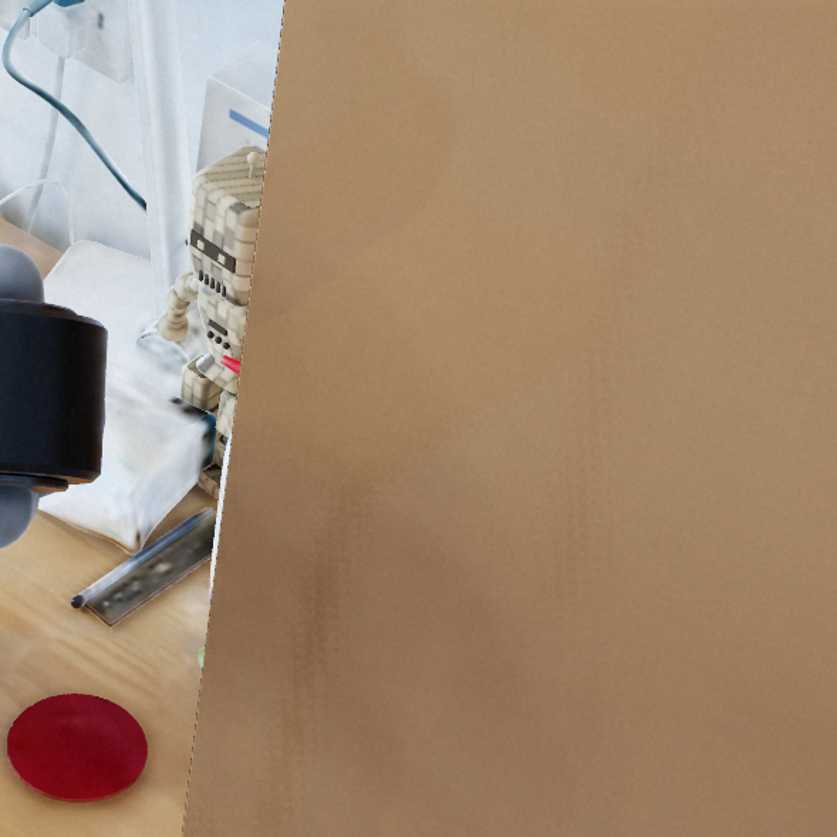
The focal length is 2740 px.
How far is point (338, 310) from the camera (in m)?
1.099
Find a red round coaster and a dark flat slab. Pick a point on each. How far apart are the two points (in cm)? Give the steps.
Red round coaster: pixel (66, 766), depth ≈ 164.5 cm
Dark flat slab: pixel (168, 562), depth ≈ 177.0 cm
Gap in the image plane ≈ 13.4 cm
Depth gap = 177.0 - 164.5 = 12.5 cm
Total distance = √(gap in the image plane² + depth gap²) = √(13.4² + 12.5²) = 18.3 cm
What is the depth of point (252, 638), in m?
1.251
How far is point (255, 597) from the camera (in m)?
1.233
